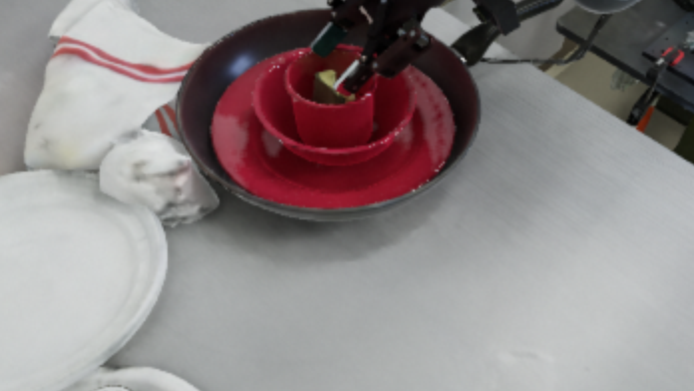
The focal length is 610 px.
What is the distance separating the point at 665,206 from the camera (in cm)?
64.1

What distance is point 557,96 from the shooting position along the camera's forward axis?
0.757 m

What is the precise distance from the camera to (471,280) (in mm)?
601

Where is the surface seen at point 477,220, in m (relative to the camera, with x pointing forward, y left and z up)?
(0.645, -0.143, -0.028)

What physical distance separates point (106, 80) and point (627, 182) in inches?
22.46

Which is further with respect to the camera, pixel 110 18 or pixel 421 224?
pixel 110 18

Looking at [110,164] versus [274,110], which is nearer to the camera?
[110,164]

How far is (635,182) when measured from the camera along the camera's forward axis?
26.16 inches

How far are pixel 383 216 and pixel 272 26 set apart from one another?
281mm

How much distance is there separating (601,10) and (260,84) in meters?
0.358

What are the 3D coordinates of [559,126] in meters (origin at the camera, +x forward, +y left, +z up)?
(0.724, -0.266, 0.086)

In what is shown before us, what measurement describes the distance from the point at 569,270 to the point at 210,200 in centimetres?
36.8

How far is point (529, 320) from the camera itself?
57.0 centimetres

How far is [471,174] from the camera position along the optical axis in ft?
2.243

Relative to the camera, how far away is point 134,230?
64.5 cm

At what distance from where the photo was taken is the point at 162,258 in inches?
24.12
